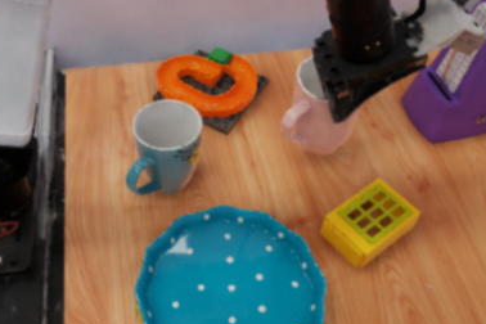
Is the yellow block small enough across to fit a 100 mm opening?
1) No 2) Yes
2)
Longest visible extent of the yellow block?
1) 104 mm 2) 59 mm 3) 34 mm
1)
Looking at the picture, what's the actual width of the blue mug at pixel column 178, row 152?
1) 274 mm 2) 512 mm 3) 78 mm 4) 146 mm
3)
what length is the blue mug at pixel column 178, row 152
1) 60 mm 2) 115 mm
2)
